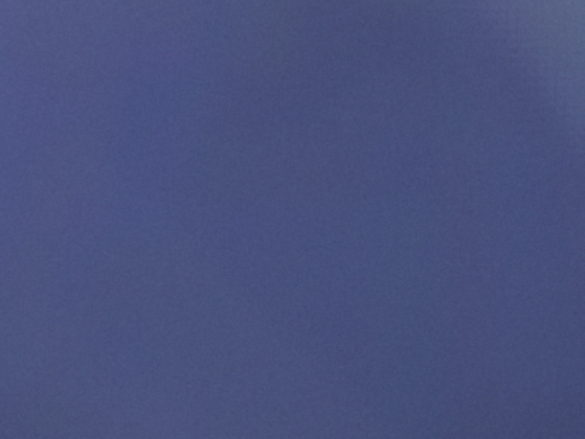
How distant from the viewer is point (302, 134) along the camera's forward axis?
81 millimetres

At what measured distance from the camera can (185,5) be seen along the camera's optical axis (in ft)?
0.29

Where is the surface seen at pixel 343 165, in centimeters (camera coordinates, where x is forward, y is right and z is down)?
(8.0, 0.4, -0.4)

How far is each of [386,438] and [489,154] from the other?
24 mm

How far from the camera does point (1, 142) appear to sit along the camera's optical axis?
0.267 ft

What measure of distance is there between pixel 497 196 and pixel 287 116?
1.7 cm

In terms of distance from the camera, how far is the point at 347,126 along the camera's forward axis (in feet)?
0.27

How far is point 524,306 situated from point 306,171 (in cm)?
1.9

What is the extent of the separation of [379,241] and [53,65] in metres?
0.03

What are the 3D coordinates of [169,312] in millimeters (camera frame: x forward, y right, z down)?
(73, -9, 6)

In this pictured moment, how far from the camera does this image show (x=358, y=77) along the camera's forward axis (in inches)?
3.31

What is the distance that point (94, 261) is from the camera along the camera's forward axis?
0.248ft

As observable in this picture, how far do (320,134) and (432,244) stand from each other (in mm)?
13

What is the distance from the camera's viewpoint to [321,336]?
0.07m

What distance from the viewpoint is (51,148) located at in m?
0.08

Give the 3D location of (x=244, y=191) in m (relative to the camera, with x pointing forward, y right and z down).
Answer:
(0.078, -0.004, -0.002)

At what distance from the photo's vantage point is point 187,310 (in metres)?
0.07
